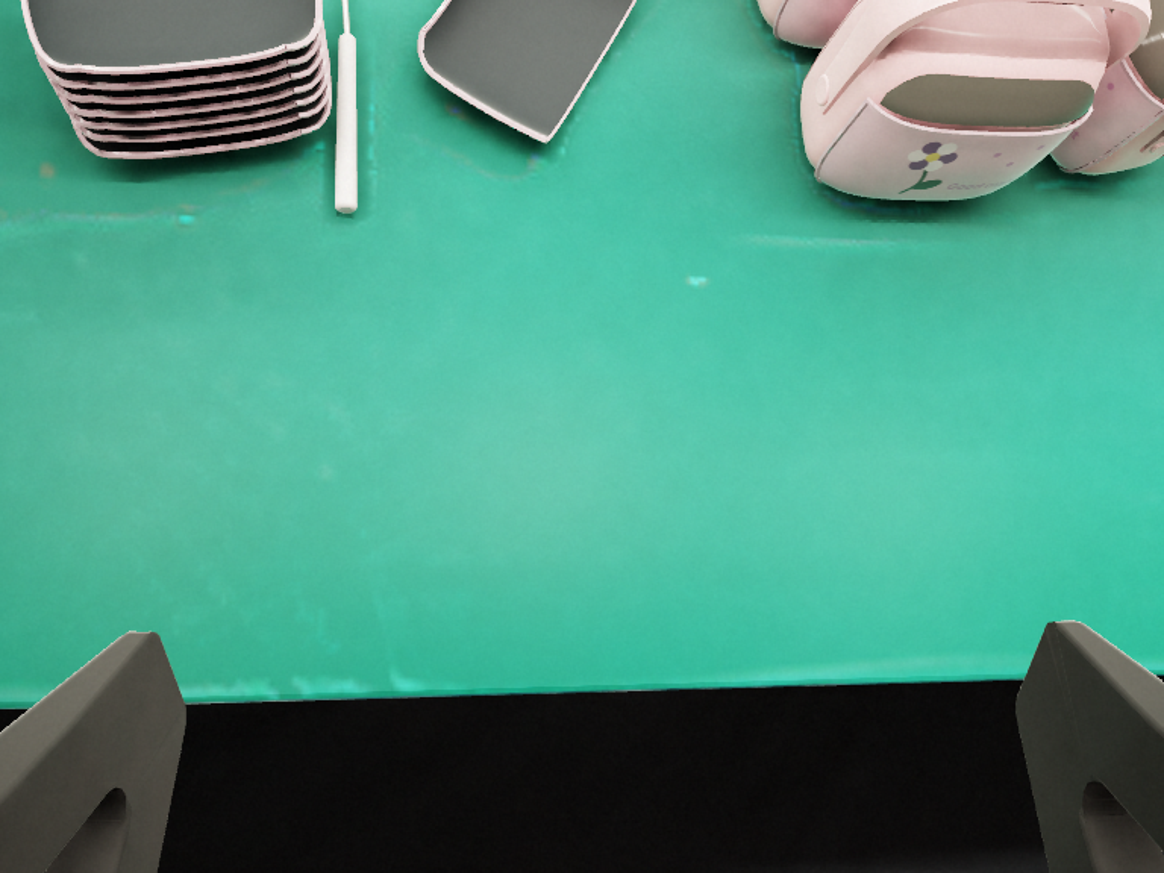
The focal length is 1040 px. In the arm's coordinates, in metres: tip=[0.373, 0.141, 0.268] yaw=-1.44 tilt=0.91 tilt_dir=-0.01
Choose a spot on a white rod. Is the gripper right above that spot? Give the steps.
White rod: pixel (346, 194)
Where the gripper would land: (446, 683)
Error right in the picture ≈ -0.046 m
Error up in the picture ≈ 0.195 m
Picture right, in the arm's axes = (cos(yaw), sin(yaw)) = (cos(-1.44), sin(-1.44)) = (0.130, -0.991)
Picture up, in the arm's axes = (-sin(yaw), cos(yaw)) = (0.991, 0.130)
Move = error right × picture right + error up × picture up = -0.046 × (0.130, -0.991) + 0.195 × (0.991, 0.130) = (0.187, 0.071) m
Target = tip + move = (0.373, 0.141) + (0.187, 0.071) = (0.560, 0.212) m
Distance to move = √(0.187² + 0.071²) = 0.200 m
Lined up (within 0.02 m)? 0.200 ≥ 0.02, so no
